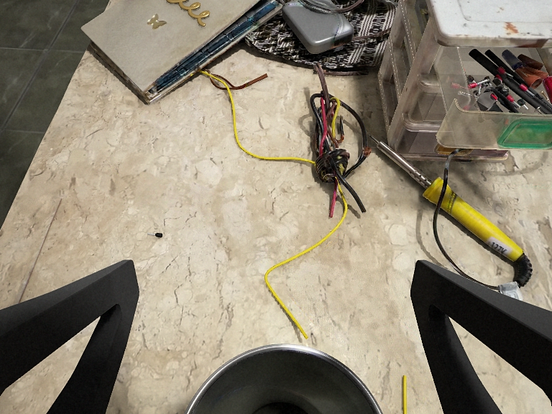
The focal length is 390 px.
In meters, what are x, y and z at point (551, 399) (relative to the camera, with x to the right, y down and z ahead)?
(0.047, 0.033, 0.066)

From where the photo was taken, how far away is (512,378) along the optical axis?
315 millimetres

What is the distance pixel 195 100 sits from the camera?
473 millimetres

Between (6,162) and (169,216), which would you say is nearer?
(169,216)

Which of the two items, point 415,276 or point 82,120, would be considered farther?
point 82,120

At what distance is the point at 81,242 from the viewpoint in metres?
0.374

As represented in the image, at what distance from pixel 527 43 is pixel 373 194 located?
0.588 feet

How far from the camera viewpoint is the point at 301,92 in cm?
48.1

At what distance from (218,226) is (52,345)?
0.303 meters

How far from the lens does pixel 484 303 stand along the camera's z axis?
8.5 cm

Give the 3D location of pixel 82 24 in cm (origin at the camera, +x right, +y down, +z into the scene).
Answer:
(-83.9, -78.9, 169.2)

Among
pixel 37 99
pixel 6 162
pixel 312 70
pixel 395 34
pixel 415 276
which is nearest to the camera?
pixel 415 276

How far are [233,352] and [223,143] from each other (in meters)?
0.225

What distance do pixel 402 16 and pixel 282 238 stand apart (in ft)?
0.839

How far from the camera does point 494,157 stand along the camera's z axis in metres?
0.421

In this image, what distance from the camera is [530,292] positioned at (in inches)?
13.85

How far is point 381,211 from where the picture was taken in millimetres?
394
